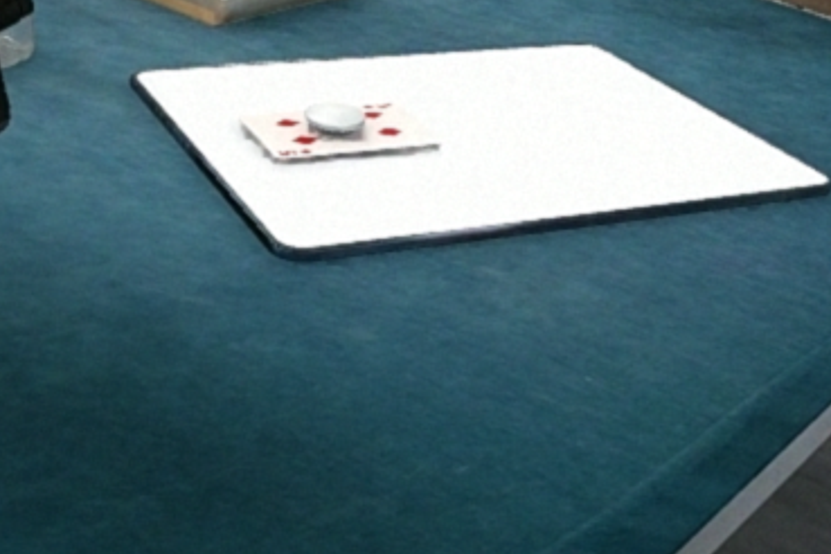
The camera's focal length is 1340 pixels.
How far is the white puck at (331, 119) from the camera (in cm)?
62.4
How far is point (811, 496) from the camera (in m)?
1.670
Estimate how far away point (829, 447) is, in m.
1.777
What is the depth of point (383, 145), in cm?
63.0
